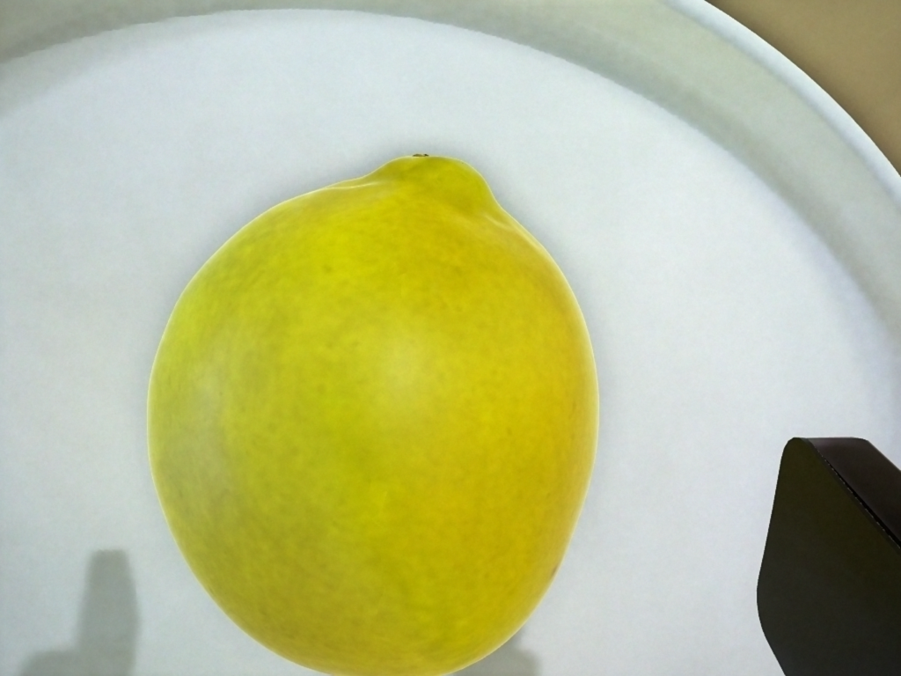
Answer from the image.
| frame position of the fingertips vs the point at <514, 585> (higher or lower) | higher |
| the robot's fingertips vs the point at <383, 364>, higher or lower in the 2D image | lower |
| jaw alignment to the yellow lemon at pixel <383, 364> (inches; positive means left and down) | 0.0, -0.3 |
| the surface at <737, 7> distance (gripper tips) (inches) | 4.2 |
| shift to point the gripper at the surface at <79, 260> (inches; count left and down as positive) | 2.4, -0.2 |
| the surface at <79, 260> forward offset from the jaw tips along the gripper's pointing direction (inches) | 2.5 |
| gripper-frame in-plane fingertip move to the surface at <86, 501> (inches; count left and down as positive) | 2.7, 1.9 |
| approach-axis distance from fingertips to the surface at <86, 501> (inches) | 2.4 |
